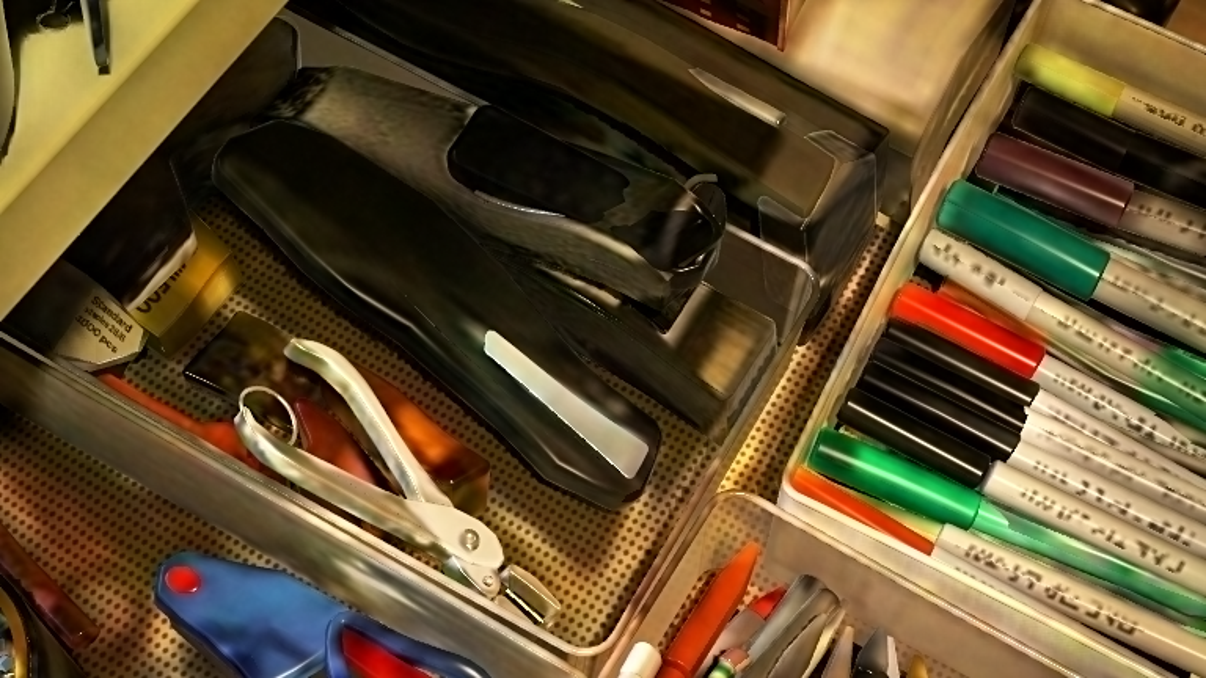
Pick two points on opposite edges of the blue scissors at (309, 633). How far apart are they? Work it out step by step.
Real size: about 10.1 cm
Opposite edges: (154, 601), (485, 670)
Apparent size = sqrt((485 - 154)^2 + (670 - 601)^2) = 338 px
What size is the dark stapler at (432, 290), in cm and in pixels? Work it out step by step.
Real size: about 16.5 cm
Opposite edges: (246, 132), (650, 475)
Apparent size = sqrt((650 - 246)^2 + (475 - 132)^2) = 530 px
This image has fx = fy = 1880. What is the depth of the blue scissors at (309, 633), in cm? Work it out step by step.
Distance = focal length * real size / apparent size = 1880 * 10.1 / 338 = 56.2 cm
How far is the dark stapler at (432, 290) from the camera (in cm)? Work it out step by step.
Distance = focal length * real size / apparent size = 1880 * 16.5 / 530 = 58.5 cm
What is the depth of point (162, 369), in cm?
61.3
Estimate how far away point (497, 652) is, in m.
0.54
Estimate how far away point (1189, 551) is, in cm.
55.7
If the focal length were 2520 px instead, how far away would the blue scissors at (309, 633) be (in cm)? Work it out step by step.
Distance = focal length * real size / apparent size = 2520 * 10.1 / 338 = 75.3 cm
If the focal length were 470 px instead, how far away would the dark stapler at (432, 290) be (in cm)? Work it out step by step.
Distance = focal length * real size / apparent size = 470 * 16.5 / 530 = 14.6 cm
